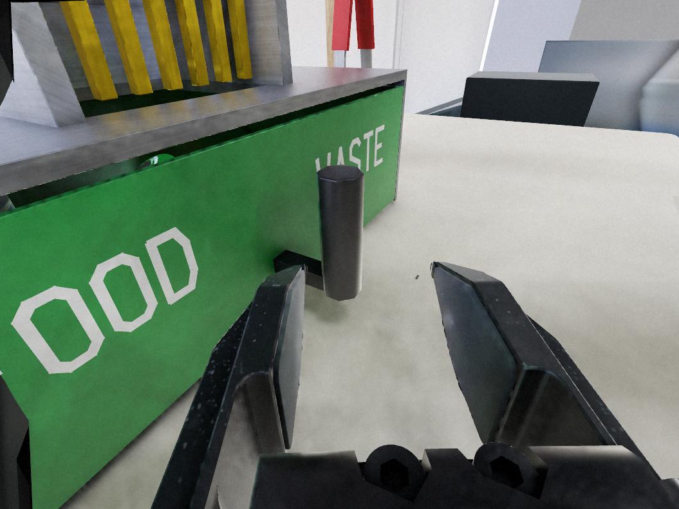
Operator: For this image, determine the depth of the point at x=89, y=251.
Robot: Looks like 8.7 centimetres.
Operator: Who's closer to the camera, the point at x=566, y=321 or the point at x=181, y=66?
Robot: It's the point at x=566, y=321.
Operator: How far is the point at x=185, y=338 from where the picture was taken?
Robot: The camera is 12.3 centimetres from the point at x=185, y=338.
